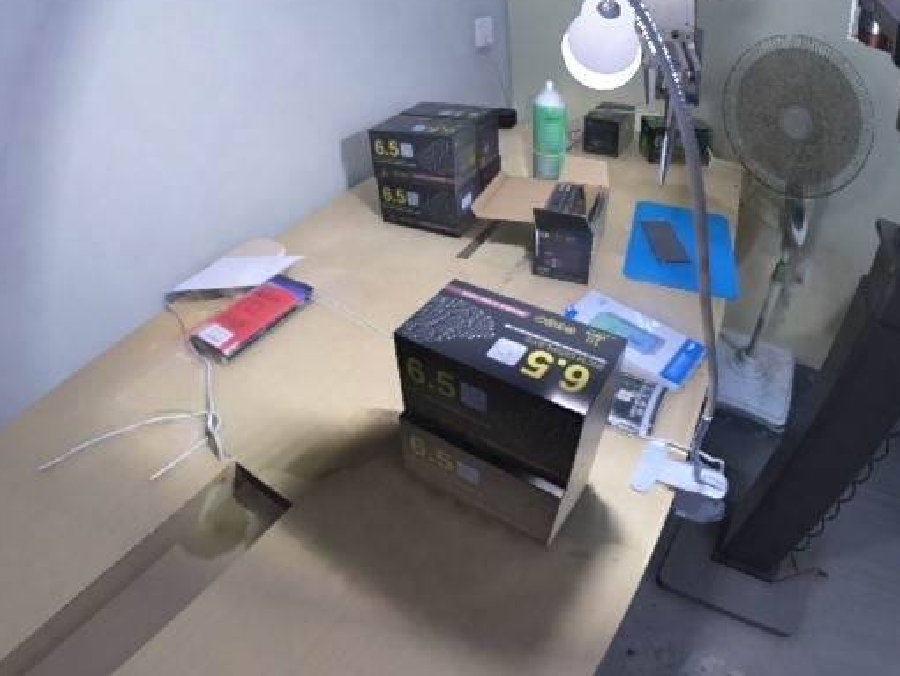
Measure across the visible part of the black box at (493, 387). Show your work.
Physical size: about 13.2 cm
Endpoints: (468, 442), (533, 305)
Size in the image = sqrt((533 - 468)^2 + (442 - 305)^2) = 152 px
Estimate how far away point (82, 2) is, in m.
0.570
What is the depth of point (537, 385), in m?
0.348
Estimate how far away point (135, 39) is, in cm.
66.2
